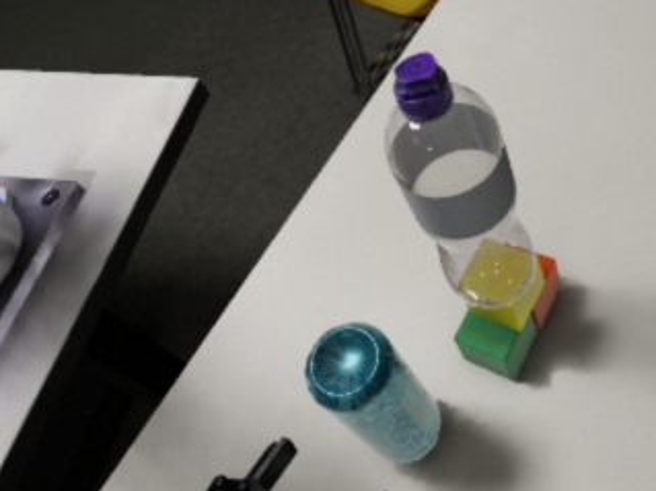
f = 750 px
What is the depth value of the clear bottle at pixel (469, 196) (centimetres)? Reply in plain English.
It's about 44.2 centimeters away.
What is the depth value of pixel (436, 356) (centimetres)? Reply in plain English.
It's about 68.6 centimeters away.
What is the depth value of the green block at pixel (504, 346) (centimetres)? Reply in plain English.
It's about 61.3 centimeters away.
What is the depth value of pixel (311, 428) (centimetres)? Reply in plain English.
It's about 69.8 centimeters away.
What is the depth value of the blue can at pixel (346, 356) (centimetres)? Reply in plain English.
It's about 54.1 centimeters away.
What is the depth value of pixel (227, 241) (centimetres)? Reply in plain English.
It's about 181.4 centimeters away.
